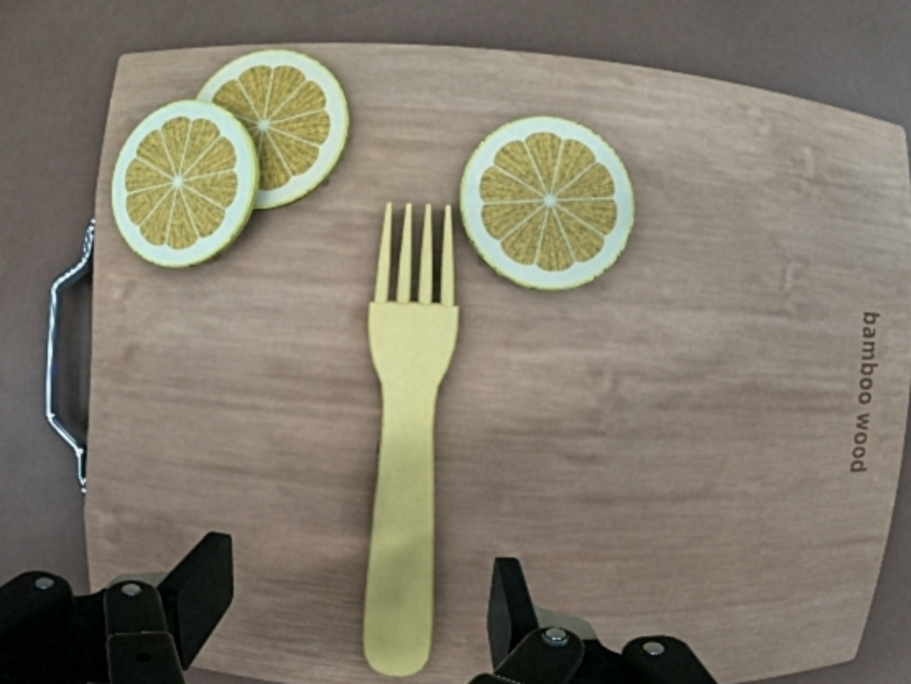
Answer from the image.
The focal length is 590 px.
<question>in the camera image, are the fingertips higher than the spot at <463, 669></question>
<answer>Yes</answer>
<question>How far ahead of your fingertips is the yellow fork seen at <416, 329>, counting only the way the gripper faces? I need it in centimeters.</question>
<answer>About 3.5cm</answer>
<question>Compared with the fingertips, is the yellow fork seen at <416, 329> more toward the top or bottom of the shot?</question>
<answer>Top</answer>
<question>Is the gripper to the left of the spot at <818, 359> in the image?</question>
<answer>Yes</answer>
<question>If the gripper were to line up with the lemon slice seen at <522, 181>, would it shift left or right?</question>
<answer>Right</answer>
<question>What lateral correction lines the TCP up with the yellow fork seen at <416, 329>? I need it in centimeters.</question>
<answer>1.4cm right</answer>
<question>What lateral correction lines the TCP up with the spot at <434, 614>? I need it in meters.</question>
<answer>0.020m right</answer>
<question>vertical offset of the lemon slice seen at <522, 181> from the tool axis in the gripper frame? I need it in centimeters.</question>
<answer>11.2cm up</answer>
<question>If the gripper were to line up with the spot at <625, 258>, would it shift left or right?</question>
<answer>Right</answer>
